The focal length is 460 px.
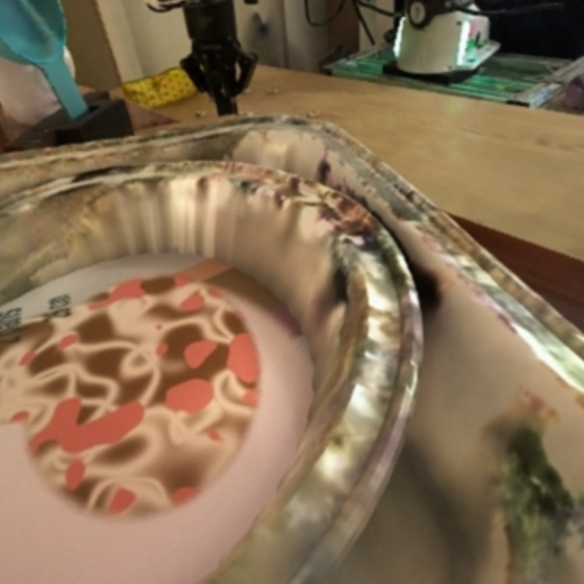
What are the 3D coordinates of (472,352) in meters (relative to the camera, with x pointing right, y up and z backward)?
(0.049, -0.016, -0.131)

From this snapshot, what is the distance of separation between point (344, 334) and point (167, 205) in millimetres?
119

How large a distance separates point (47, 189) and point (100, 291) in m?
0.06

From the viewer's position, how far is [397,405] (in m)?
0.11

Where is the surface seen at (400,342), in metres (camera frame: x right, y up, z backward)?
(0.028, -0.013, -0.124)

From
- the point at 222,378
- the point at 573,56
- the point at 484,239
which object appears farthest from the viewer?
the point at 573,56

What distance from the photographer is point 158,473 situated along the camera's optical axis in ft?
0.45

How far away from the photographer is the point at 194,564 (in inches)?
4.69

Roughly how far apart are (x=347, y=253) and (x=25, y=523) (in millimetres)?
125

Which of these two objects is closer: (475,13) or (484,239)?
(484,239)

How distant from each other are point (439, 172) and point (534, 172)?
0.11 meters

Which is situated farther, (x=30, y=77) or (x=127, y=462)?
(x=30, y=77)

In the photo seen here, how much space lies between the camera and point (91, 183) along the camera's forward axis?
0.21 meters

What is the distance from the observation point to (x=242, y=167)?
206mm

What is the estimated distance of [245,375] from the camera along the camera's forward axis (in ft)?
0.54

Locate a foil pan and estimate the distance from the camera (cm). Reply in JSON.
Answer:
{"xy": [348, 417], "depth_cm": 10.7}

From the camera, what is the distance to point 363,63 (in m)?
1.11

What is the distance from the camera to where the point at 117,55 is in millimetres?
2171
